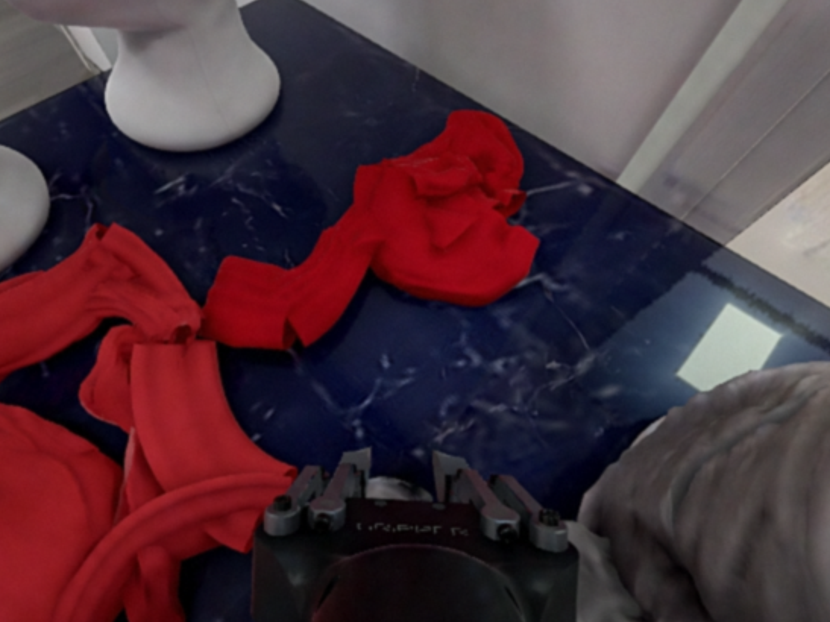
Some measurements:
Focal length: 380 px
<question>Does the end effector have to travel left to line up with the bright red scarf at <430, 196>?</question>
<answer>nope</answer>
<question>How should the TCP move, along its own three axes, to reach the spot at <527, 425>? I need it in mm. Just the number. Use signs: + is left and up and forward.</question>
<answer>(-79, 13, 15)</answer>
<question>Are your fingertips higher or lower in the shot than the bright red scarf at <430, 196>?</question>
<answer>lower</answer>
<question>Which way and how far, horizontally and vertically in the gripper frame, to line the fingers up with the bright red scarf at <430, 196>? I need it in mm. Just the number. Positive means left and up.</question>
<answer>(-22, 169)</answer>
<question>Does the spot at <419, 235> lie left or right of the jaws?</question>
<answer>right</answer>
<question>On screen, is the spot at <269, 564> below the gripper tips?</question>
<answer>yep</answer>
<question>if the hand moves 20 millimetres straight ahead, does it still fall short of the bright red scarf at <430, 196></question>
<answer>yep</answer>
